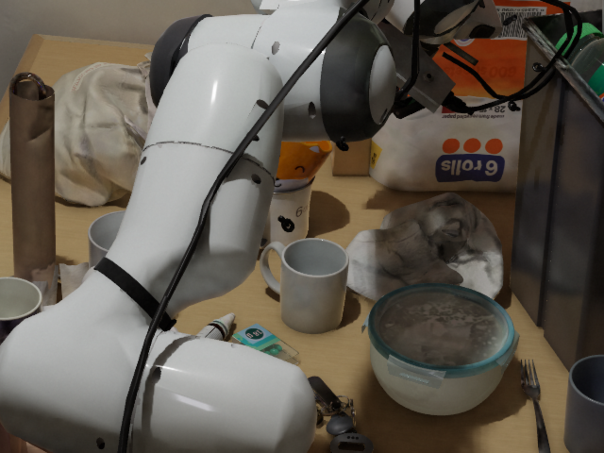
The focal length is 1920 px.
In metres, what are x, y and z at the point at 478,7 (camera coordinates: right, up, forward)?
(0.196, 0.243, 2.136)

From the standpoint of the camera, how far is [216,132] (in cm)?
151.0

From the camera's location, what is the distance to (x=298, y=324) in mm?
2195

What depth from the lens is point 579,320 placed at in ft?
6.907

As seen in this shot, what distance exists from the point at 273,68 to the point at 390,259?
2.426 feet

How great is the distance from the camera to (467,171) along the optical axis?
2.453m

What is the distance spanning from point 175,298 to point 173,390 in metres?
0.097

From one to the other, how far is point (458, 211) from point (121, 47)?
0.691m

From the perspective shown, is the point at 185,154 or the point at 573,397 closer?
the point at 185,154

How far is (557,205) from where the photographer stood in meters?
2.110

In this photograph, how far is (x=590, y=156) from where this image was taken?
200.5cm

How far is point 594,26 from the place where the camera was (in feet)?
6.797

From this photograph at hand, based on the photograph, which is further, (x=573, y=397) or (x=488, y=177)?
(x=488, y=177)

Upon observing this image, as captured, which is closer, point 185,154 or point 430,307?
point 185,154

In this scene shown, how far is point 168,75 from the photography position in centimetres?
162.6

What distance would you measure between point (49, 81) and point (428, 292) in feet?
2.464

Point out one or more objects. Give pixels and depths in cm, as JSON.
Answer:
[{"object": "blue-grey mug", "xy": [598, 426], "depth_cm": 199.8}, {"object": "small white mug", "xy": [325, 277], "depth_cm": 215.4}]

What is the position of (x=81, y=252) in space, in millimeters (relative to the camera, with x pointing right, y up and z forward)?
(-265, -31, 2313)
